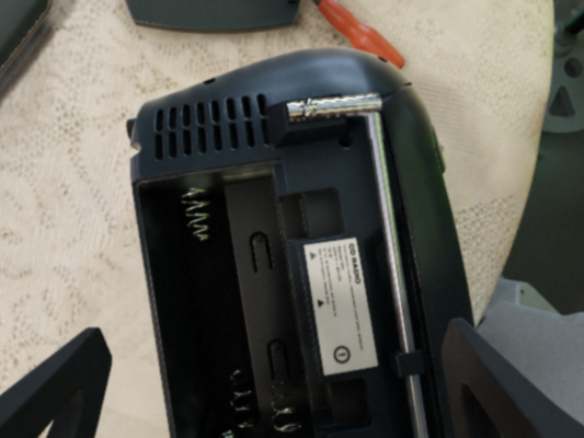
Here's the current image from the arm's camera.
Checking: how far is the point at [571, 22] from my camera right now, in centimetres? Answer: 121.1
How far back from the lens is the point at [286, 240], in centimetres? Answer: 17.5
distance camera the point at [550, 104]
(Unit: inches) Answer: 49.2
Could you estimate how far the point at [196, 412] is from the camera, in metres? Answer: 0.202
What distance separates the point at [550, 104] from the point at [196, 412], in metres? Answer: 1.383
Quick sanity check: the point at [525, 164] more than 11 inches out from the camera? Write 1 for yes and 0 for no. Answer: 1
